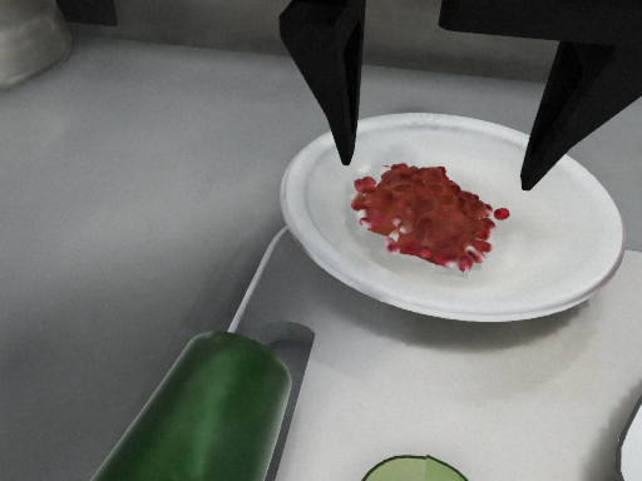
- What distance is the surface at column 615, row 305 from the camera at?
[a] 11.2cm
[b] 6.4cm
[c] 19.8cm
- c
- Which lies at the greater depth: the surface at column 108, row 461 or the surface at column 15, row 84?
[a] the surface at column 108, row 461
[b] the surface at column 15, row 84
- b
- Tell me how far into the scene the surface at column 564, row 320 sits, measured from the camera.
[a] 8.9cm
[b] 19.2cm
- b
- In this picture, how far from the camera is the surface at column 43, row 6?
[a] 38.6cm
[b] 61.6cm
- a
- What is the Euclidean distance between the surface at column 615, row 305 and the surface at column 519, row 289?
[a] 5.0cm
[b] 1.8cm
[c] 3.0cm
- a
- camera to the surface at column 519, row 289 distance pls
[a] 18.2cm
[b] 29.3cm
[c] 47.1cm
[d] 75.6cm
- a
